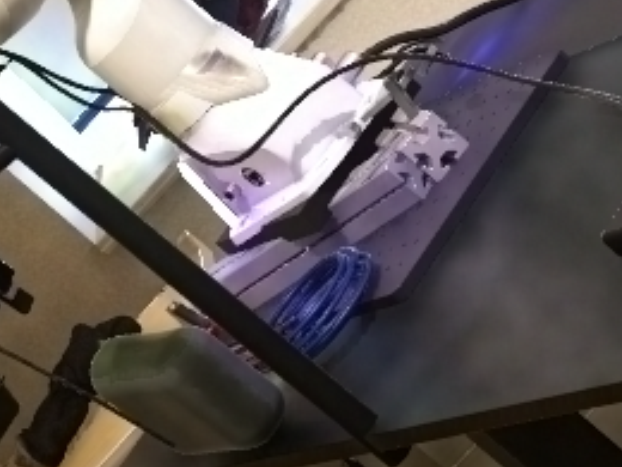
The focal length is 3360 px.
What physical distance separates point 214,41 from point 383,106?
0.193 meters

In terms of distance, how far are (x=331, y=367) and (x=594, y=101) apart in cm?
32.8

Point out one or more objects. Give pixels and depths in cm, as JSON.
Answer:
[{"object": "thick black cable", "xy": [405, 39], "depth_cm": 314.4}, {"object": "grey-green rounded case", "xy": [190, 379], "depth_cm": 284.8}]

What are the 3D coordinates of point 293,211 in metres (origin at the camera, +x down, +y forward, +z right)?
(-0.019, 3.030, -0.016)

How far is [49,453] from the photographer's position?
3640mm

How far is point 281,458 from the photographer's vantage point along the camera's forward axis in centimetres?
284.5

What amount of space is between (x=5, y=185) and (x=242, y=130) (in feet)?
2.874

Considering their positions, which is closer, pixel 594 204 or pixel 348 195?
pixel 594 204

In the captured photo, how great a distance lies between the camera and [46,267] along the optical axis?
3.905 m

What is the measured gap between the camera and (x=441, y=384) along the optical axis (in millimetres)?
2615

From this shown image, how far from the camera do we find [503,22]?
10.567 ft

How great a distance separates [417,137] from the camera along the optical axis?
2.992 meters

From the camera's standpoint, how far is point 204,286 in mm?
2643

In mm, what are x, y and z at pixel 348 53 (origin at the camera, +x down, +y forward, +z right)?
(-167, 3123, 34)

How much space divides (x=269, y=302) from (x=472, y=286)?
46.9 centimetres

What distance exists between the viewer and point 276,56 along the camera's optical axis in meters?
3.093
